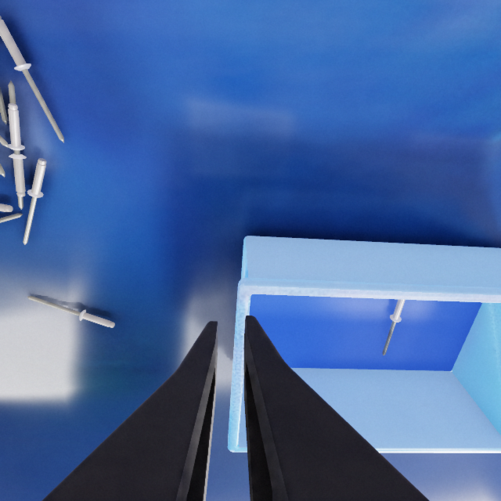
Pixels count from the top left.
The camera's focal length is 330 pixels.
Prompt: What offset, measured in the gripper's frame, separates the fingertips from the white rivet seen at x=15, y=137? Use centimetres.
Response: 8.8 cm to the left, 5.5 cm up, 5.9 cm forward

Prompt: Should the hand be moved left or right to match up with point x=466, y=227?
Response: right

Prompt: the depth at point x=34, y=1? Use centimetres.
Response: 12.1 cm

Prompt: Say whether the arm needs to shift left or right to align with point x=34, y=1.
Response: left

